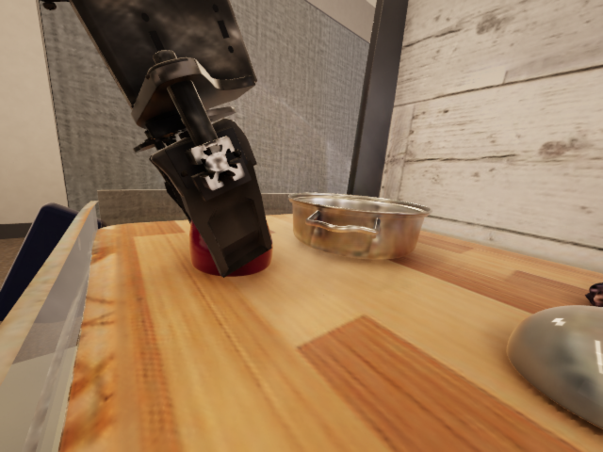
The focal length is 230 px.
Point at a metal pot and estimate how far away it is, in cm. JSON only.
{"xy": [362, 219], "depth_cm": 12.6}
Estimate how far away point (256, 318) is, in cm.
7.6
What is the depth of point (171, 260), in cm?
11.6
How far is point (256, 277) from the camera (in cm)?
10.5
